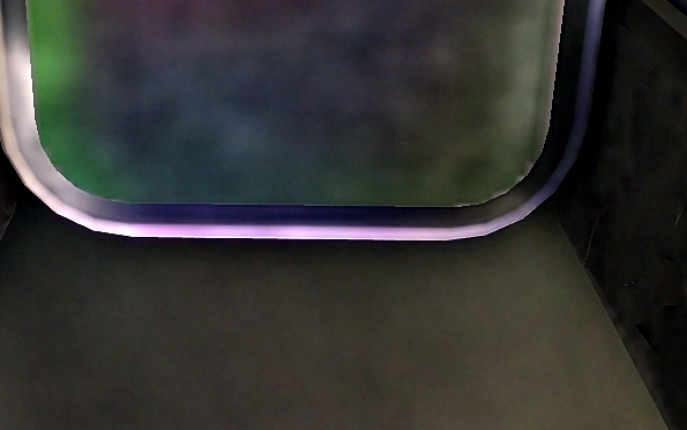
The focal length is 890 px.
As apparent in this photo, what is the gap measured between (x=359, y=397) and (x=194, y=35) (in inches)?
1.95

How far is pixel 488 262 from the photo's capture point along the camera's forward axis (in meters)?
0.096

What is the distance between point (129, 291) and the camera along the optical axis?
9.4cm

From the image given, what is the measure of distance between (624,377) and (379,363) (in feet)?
0.091

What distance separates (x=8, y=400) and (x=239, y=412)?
0.026 meters

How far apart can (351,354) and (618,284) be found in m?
0.036

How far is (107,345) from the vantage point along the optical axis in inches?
3.78

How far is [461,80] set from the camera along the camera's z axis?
7.1 cm

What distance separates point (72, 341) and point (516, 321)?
0.160ft

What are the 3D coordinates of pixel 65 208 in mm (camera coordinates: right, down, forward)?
(-23, -1, 73)

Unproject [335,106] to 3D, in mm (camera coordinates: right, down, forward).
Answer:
(-1, -9, 71)

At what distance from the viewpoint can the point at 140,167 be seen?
72 mm

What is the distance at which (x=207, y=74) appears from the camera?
69mm

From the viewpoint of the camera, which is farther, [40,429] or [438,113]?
[40,429]

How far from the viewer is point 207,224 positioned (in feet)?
0.245

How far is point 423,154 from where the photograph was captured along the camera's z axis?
0.073 metres

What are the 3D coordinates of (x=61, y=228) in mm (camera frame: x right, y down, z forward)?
(-29, 1, 91)

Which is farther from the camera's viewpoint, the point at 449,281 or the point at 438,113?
the point at 449,281

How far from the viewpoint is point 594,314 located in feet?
0.327
